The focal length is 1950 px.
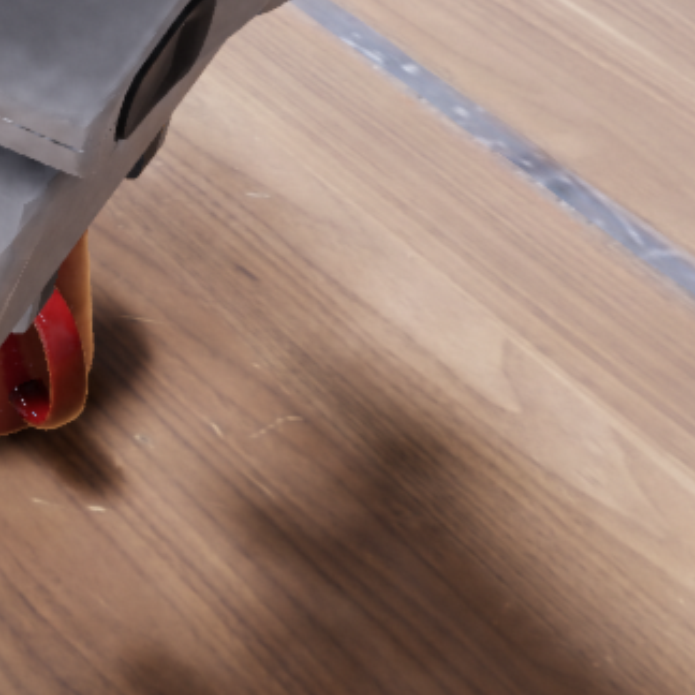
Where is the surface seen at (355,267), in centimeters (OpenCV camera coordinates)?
(0.3, -2.9, 71.3)

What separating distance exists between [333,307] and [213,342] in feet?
0.154

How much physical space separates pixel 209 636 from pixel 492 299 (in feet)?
0.634

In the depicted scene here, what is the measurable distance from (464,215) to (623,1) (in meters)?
0.191

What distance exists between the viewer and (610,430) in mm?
648

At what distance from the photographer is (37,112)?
35.5cm

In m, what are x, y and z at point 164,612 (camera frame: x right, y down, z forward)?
(-0.054, 0.078, 0.572)

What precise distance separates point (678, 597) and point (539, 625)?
4.6 cm

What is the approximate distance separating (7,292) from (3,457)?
241 millimetres

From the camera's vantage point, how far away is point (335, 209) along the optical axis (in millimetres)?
742

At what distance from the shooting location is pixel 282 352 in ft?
2.203

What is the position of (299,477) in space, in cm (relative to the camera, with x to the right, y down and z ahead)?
(-1.5, 4.1, 62.2)

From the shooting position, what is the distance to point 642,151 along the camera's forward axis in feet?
2.576

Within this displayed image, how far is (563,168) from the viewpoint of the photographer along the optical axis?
30.39 inches

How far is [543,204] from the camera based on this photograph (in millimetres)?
751

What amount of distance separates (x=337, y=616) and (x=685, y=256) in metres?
0.231

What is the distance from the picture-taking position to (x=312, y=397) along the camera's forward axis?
2.143ft

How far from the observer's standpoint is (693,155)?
0.785m
